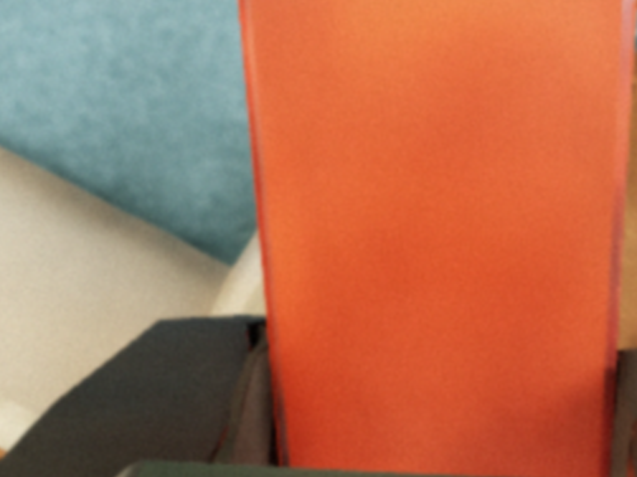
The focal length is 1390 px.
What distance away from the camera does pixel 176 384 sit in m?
0.108

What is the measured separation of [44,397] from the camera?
0.532 ft

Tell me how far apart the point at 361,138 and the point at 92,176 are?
0.358 ft

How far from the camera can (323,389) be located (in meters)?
0.114

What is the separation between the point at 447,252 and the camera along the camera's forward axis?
0.352ft

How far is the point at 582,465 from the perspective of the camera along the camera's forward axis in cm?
11.4

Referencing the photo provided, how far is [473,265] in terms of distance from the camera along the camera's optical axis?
107 mm

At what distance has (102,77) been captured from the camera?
0.199 meters

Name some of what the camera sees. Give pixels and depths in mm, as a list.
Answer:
- red block (392, 186): 105 mm

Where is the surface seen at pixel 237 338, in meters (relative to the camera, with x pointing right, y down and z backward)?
(-0.007, 0.008, -0.116)

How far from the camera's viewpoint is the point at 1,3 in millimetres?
194

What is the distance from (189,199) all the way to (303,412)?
96 mm

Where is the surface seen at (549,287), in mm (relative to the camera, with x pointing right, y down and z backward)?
(18, 4, -107)
